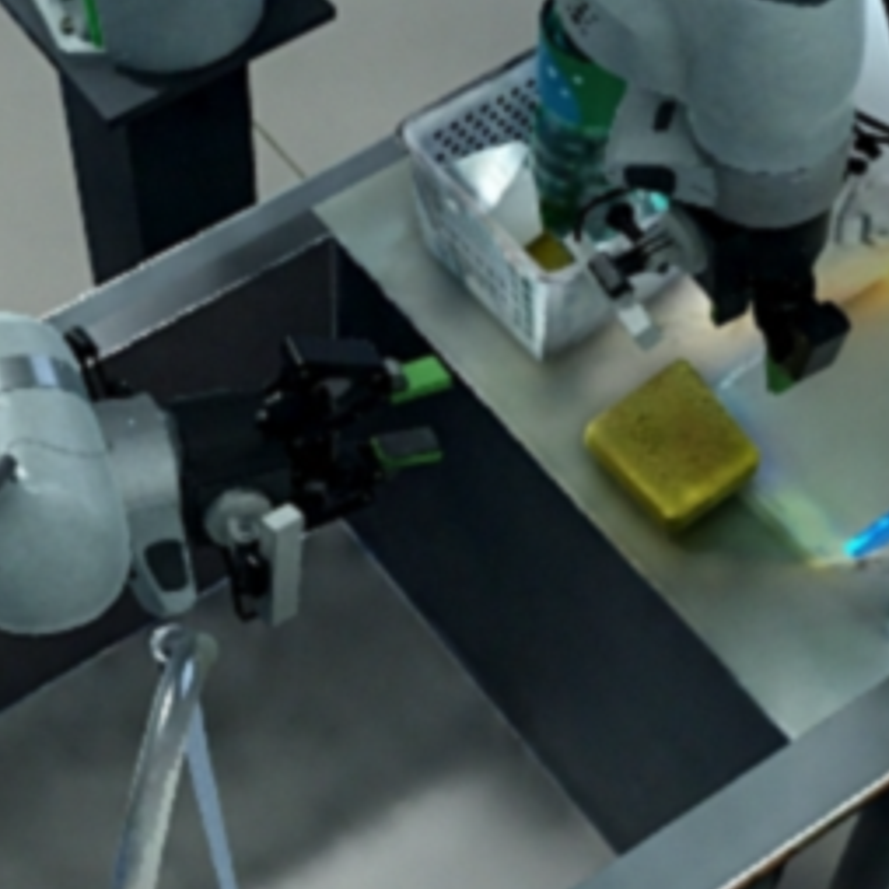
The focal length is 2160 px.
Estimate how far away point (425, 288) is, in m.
1.479
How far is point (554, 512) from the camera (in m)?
1.411
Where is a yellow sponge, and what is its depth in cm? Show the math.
Position in the image: (652, 428)
Endpoints: (630, 394), (715, 503)
Size in the image = sqrt((715 - 630)^2 + (503 - 394)^2) = 138 px
True size: about 9.2 cm
Distance = focal length * true size / size in the image = 2160 * 9.2 / 138 = 144.0 cm
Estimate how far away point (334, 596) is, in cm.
174.3
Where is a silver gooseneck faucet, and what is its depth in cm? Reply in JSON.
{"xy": [166, 729], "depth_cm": 92.2}
